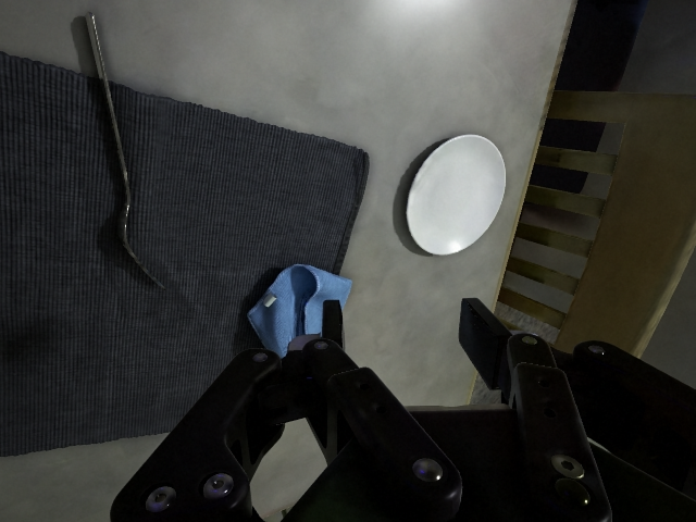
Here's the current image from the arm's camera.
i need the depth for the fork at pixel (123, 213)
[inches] About 11.4 inches from the camera.
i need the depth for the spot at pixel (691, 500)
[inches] About 2.8 inches from the camera.
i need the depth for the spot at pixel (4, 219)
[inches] About 10.6 inches from the camera.
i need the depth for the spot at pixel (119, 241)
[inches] About 12.0 inches from the camera.
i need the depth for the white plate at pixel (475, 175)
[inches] About 17.4 inches from the camera.
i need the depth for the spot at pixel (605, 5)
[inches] About 32.2 inches from the camera.
